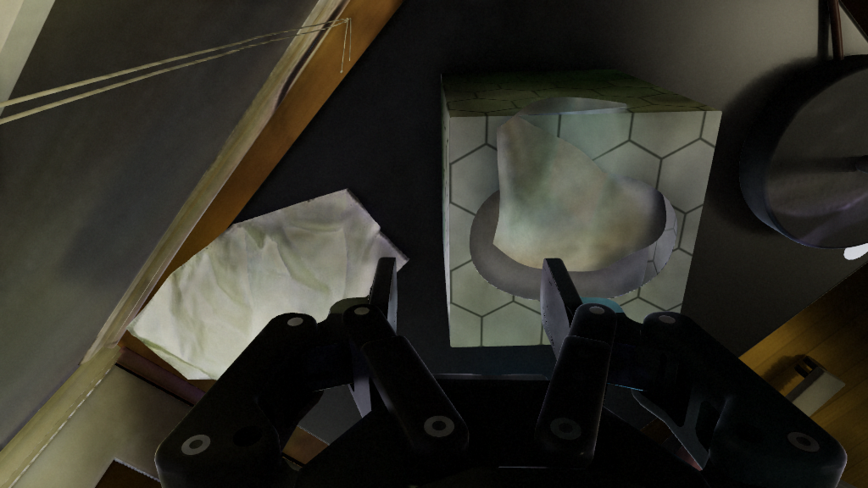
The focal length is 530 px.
Say whether the arm needs to shift left or right to align with the lamp cord.
right
Relative to where the hand is now, is point column 30, row 133 left or right?
left
L/R offset to point column 21, row 220 from the tips in inches? Leave out the unit. Positive means right.
-11.7
Point column 814, row 15, left of the hand or right of it?
right
The lamp cord: still ahead of the fingertips after they advance 9 inches in the direction they face?
nope
After a 3 inches push forward along its pointing axis, is the end effector still shy of point column 814, row 15?
yep
find the forward offset of point column 21, row 220 from the fingertips along the gripper's axis
Report lengths in inches. Leave out the unit.
6.2
